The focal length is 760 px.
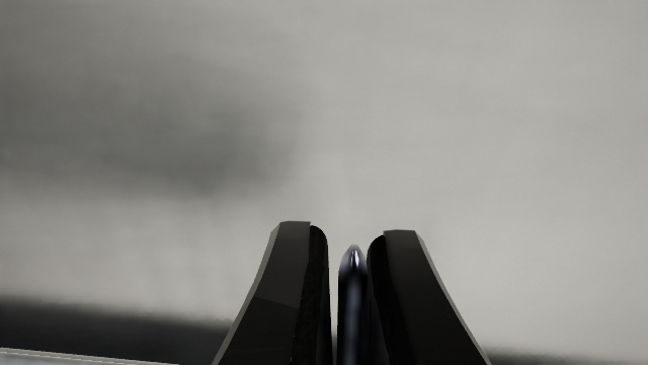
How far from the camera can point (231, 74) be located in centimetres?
8.9

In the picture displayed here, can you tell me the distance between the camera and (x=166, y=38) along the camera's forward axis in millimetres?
85

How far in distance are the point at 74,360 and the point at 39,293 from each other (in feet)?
0.04

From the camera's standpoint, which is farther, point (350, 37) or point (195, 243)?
point (195, 243)

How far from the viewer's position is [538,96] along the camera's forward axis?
0.300ft

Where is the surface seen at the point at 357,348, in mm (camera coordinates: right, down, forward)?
(3, 16, 72)

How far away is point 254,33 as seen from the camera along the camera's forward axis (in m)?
0.08

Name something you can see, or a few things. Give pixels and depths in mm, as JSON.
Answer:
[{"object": "metal skewer", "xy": [348, 310], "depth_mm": 66}]

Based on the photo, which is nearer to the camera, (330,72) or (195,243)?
(330,72)

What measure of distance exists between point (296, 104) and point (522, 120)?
0.092 feet

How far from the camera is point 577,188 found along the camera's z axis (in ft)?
0.34

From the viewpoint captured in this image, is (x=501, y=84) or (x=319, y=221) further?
(x=319, y=221)

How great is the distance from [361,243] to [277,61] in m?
0.04

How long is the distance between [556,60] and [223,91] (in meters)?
0.04

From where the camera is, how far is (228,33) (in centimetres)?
8.4

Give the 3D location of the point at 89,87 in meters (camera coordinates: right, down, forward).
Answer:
(-0.028, -0.011, 0.090)

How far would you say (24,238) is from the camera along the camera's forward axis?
0.372ft

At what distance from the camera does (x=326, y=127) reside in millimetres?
95
